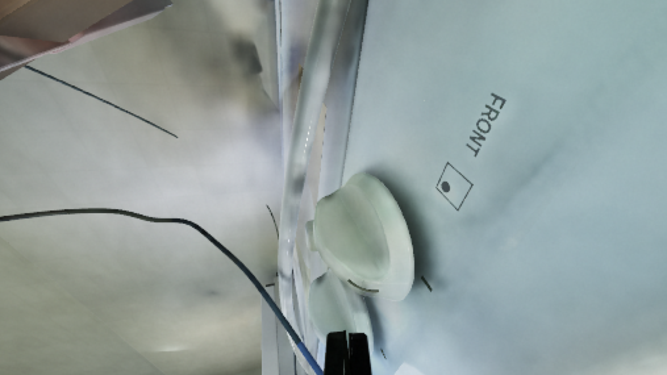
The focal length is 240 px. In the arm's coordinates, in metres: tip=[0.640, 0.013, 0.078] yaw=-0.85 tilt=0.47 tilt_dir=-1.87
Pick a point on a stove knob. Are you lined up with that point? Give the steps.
Stove knob: at (365, 217)
Spot straight below the gripper: (305, 169)
Gap right in the image ~ 0.015 m
Gap up in the image ~ 0.037 m (as if seen from straight overhead; perspective puts the point's pixel below the landing spot)
Image right, in the arm's axes = (cos(yaw), sin(yaw)) = (cos(-0.85), sin(-0.85)) = (0.660, -0.751)
Image up, in the arm's axes = (-sin(yaw), cos(yaw)) = (0.751, 0.660)
Move = gap right * image right + gap up * image up = 0.015 * (0.660, -0.751) + 0.037 * (0.751, 0.660) = (0.038, 0.013) m
Goal = tip + move = (0.640, 0.013) + (0.038, 0.013) = (0.678, 0.026) m
Length of the move = sqrt(0.038**2 + 0.013**2) = 0.040 m
Lined up (within 0.02 m)? 0.040 >= 0.02, so no
